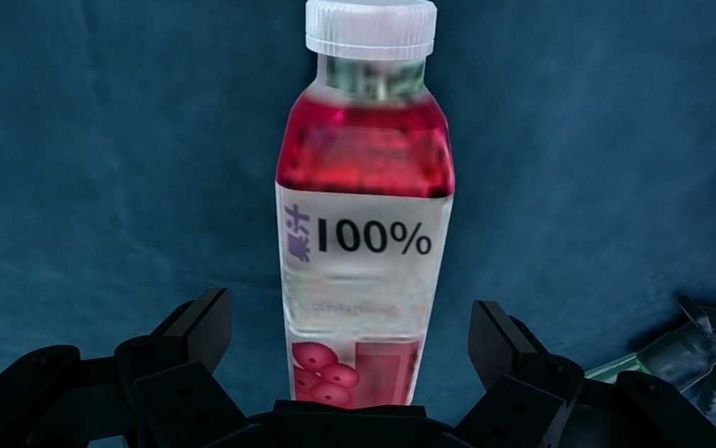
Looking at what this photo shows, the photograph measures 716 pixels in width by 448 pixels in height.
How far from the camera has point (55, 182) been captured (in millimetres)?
187

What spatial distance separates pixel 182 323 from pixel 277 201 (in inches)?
1.80

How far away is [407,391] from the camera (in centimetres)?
18.0

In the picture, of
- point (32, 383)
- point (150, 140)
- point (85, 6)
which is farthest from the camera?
point (150, 140)

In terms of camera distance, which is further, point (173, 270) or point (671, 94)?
point (173, 270)

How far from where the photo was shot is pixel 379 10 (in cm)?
10.5

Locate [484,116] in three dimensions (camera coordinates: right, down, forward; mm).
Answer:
(52, -44, 168)

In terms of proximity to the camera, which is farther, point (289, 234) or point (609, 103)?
point (609, 103)

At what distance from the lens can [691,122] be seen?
0.168 meters

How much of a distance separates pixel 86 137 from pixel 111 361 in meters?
0.117

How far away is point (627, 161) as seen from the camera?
0.178 metres

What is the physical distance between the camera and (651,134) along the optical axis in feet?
0.561

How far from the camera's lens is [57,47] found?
15.5 cm

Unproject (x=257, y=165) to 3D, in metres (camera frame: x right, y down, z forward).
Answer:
(-0.045, -0.026, 0.181)

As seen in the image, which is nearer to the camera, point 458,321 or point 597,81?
point 597,81

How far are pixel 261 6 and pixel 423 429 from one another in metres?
0.144

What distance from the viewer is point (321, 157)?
0.119 meters

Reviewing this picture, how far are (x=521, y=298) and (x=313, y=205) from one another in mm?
149

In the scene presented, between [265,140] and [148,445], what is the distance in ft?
0.409

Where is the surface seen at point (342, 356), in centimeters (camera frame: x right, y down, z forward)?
(-0.6, 5.4, 16.5)

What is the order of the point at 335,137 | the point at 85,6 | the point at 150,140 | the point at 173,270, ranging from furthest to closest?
the point at 173,270
the point at 150,140
the point at 85,6
the point at 335,137

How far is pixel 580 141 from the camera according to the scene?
0.568 ft

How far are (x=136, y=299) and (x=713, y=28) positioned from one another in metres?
0.289
